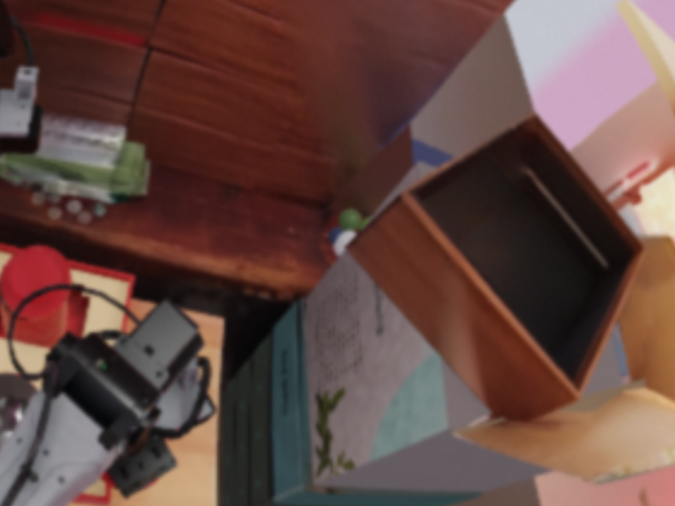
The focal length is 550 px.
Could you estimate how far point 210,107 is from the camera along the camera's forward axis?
83.1 centimetres

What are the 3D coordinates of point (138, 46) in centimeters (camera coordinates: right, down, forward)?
(-29.9, -29.5, 73.0)

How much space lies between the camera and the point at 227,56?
753 millimetres

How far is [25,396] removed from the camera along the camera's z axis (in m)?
0.626

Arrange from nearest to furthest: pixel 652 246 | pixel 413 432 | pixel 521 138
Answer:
1. pixel 413 432
2. pixel 521 138
3. pixel 652 246

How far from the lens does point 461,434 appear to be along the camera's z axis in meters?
0.496

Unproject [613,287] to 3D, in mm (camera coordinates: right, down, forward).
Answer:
(341, 41, 616)

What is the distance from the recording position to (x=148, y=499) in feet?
2.181

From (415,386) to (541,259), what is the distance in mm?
255

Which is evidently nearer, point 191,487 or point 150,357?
point 150,357

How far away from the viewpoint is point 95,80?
0.769m

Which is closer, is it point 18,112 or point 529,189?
point 18,112

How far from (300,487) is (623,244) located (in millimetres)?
574

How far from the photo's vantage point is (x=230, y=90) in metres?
0.806

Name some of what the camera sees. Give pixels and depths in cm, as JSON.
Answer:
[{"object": "wooden drawer box", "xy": [492, 304], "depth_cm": 45.9}, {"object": "teal carton", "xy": [285, 459], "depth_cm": 81.5}]

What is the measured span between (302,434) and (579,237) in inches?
19.35

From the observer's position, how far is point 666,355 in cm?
67.4

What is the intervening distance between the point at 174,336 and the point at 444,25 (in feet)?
1.749
